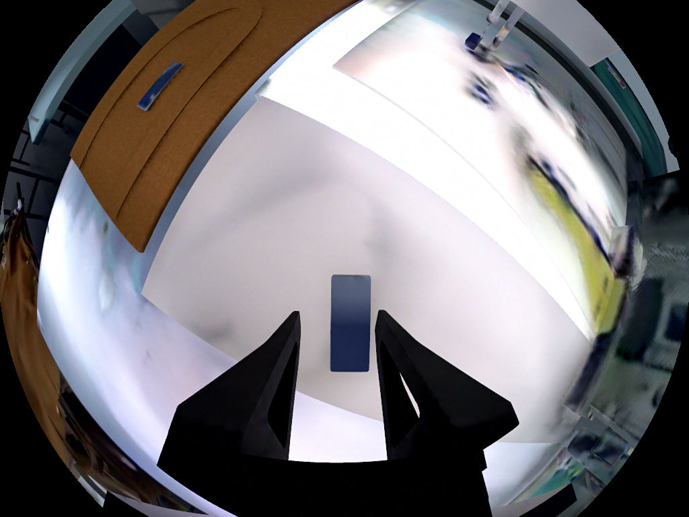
Tell me the distance from the camera to the blue rectangular slab at (349, 329). (in cm) Reply in plain English.

13 centimetres, roughly.

So which is further, the spot at pixel (126, 221) or the spot at pixel (203, 394)? Reply in plain English.

The spot at pixel (126, 221).

what depth is the spot at pixel (183, 110) at
(in cm) Reply in plain English.

It's 14 centimetres away.

the spot at pixel (341, 291) further from lens than the spot at pixel (286, 389)
True or false?

True.

Is the spot at pixel (273, 411) less than 14 centimetres away from where the picture was taken? True or false?

True.

Find out if the spot at pixel (247, 480) is farther than 1.3 centimetres from the camera
True or false?

True.

distance from the spot at pixel (247, 480) to the blue rectangular slab at (349, 329)? (in cm) Reply in plain English.

roughly 10 centimetres

Judging from the image, how far is the spot at pixel (183, 110) from the spot at pixel (286, 389)? (in cm) Reply in plain English.

About 21 centimetres.

